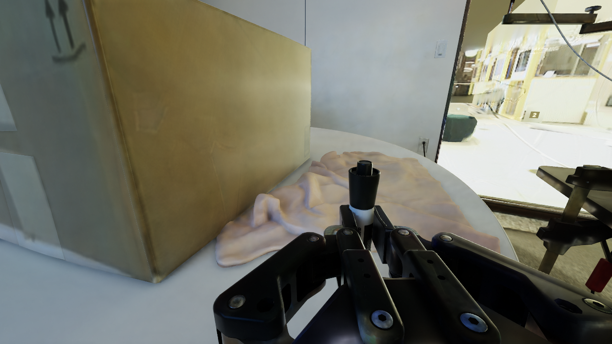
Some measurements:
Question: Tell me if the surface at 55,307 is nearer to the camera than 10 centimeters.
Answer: No.

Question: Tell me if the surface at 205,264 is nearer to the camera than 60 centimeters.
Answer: Yes.

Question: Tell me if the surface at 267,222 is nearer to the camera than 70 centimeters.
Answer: Yes.

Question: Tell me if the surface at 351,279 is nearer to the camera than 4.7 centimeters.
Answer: No.

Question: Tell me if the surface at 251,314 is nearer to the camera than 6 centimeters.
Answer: No.

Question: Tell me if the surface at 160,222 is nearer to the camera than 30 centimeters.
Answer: Yes.

